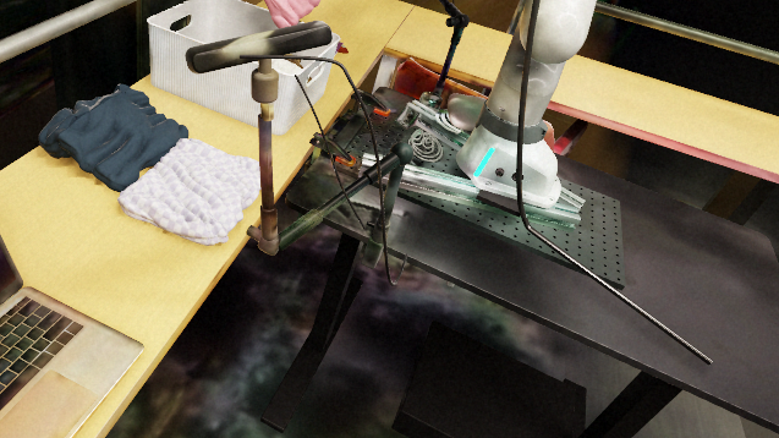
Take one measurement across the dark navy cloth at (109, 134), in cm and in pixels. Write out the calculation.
Actual size ≈ 18.6 cm
Edge pixels: (74, 105), (148, 166)
Size in the image = √((148 - 74)² + (166 - 105)²) = 96 px
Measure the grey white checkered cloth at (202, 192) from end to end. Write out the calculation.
Actual size ≈ 19.5 cm
Edge pixels: (148, 170), (244, 209)
Size in the image = √((244 - 148)² + (209 - 170)²) = 104 px
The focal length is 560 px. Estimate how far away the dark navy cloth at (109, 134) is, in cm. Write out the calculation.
Depth = focal length · actual size / size in the image = 560 · 18.6 / 96 = 108.5 cm
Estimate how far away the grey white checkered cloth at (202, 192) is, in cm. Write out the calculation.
Depth = focal length · actual size / size in the image = 560 · 19.5 / 104 = 105.0 cm
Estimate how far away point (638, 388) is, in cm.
132.1
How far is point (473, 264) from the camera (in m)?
1.043
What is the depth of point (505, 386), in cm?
161.6
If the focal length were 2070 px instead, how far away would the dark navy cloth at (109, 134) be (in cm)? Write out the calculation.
Depth = focal length · actual size / size in the image = 2070 · 18.6 / 96 = 401.1 cm
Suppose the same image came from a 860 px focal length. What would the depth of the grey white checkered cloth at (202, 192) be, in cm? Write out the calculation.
Depth = focal length · actual size / size in the image = 860 · 19.5 / 104 = 161.2 cm
